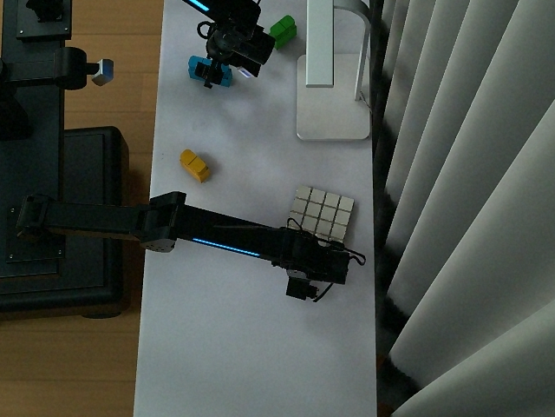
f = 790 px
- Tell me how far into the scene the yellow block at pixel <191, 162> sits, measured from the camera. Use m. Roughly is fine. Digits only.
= 1.7
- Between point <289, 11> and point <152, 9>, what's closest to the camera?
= point <289, 11>
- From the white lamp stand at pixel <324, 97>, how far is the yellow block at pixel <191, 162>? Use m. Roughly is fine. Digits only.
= 0.3
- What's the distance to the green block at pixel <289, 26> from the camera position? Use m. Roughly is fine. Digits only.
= 1.8
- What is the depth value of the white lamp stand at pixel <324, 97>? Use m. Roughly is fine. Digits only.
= 1.8
